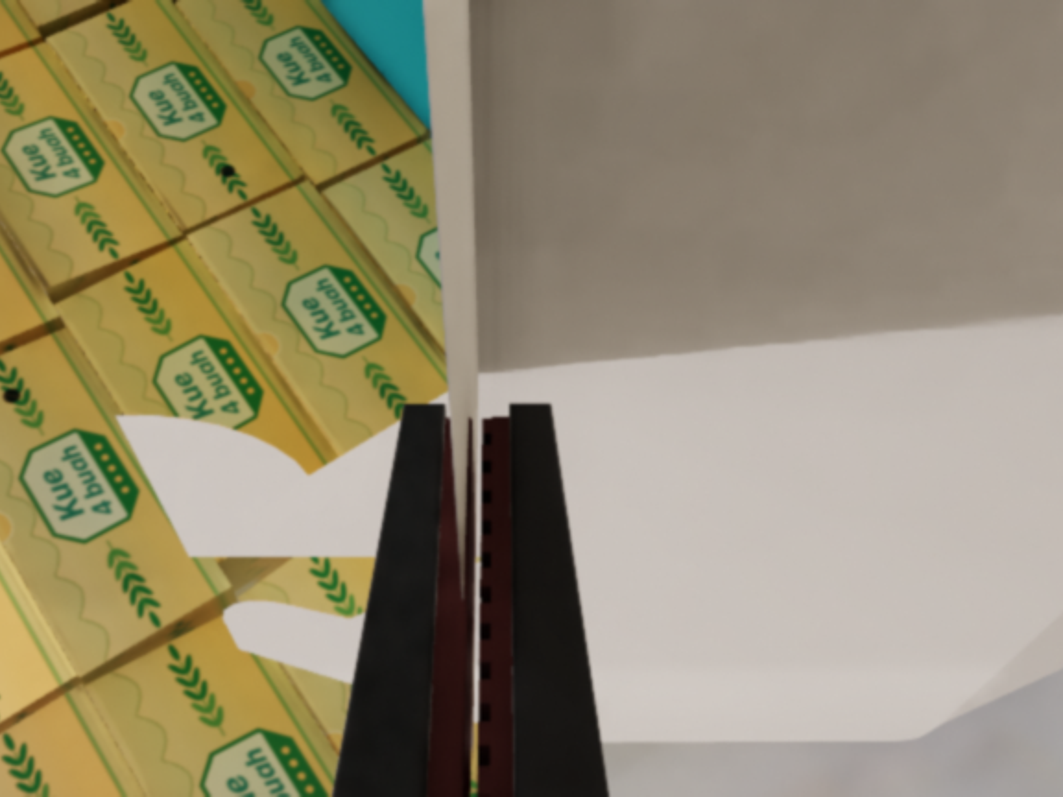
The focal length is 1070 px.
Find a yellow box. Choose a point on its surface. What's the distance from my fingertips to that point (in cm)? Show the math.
Where the fingertips would meet: pixel (478, 489), depth: about 12.5 cm
Yellow box: pixel (301, 320), depth: about 48.9 cm
Forward = object depth - fingertip depth = 48.9 - 12.5 = 36.4 cm
Right of the fingertips: about -8.7 cm
Down from the fingertips: about -4.6 cm
Distance = sqrt(forward^2 + right^2 + down^2) = sqrt(36.4^2 + (-8.7)^2 + (-4.6)^2) = 37.7 cm
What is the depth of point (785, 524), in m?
0.222
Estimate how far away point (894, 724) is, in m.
0.331
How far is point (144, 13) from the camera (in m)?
0.559
